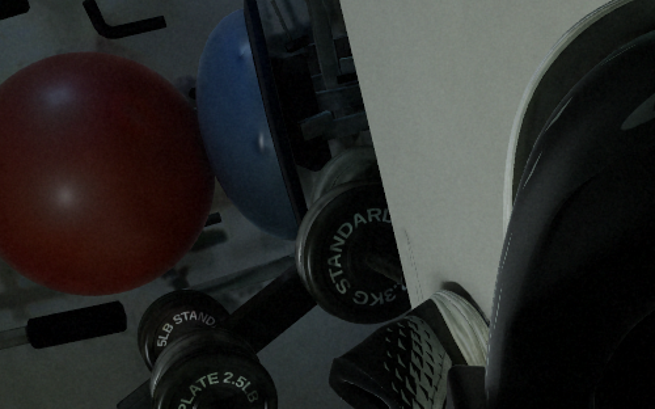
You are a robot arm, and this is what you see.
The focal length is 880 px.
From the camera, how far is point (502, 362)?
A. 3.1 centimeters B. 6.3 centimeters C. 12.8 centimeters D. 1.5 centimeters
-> C
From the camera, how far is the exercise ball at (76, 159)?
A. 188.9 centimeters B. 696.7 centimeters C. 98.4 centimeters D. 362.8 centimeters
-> A
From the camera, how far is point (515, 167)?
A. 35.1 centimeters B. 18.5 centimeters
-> B
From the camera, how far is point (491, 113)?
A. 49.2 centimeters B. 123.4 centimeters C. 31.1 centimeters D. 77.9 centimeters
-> A
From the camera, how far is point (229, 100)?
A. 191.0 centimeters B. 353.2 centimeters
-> A
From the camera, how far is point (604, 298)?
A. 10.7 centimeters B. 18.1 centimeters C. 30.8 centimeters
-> A
